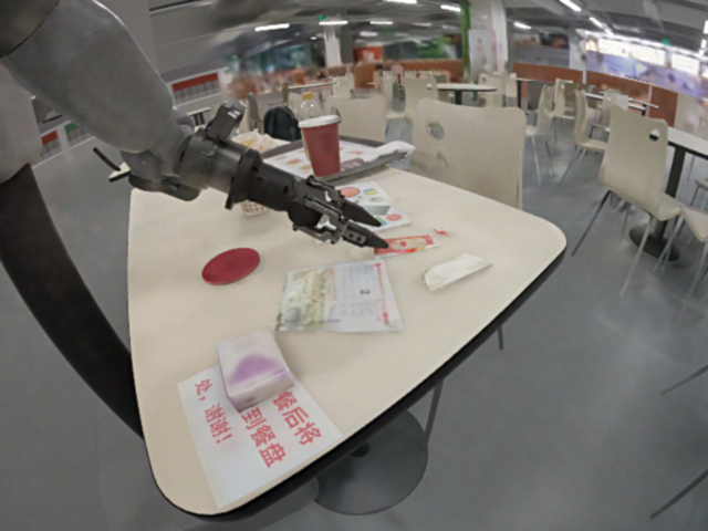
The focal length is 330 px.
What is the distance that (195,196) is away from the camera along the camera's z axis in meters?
0.358

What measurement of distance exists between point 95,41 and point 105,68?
0.024 metres

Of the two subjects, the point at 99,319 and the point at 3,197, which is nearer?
the point at 3,197

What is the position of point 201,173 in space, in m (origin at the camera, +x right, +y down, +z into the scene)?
(-0.168, -0.102, 0.326)

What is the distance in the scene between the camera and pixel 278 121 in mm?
1674

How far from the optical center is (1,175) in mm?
256

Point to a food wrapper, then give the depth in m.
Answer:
(264, 139), 0.937 m

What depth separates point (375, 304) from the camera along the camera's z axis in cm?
33.9

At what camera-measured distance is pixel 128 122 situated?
20.6 cm

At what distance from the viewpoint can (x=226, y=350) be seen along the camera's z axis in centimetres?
28.0

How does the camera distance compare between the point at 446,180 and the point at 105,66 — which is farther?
the point at 446,180

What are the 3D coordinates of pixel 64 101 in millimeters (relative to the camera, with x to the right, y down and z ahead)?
(-187, -106, 134)

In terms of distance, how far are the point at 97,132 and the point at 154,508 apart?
81.8cm

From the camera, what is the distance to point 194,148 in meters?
0.311

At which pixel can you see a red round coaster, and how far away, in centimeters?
(240, 262), 44.2 centimeters

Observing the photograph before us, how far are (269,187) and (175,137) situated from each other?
0.396 ft

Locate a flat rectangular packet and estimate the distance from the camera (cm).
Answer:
(335, 303), 34.8 cm

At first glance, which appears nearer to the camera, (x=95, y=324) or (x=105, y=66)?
(x=105, y=66)

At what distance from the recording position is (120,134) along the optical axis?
20.5 cm

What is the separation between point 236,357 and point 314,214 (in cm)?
17.5

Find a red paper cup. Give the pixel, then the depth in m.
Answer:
(314, 137), 0.640 m

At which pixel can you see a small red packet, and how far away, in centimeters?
(410,242), 43.0 centimeters

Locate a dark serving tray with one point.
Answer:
(354, 169)
